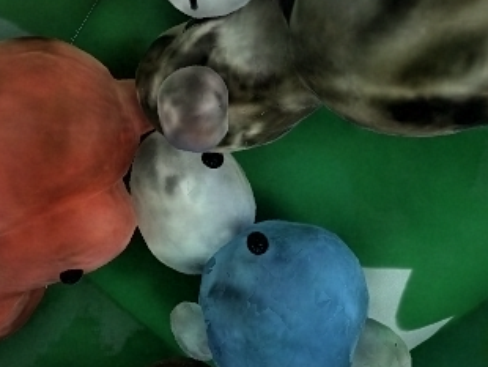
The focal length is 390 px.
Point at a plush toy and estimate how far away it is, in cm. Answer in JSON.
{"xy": [260, 309], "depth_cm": 5.7}
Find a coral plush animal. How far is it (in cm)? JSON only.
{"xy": [51, 155], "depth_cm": 6.0}
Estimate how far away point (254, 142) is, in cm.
6.5
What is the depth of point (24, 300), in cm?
8.7
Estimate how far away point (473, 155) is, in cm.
7.7
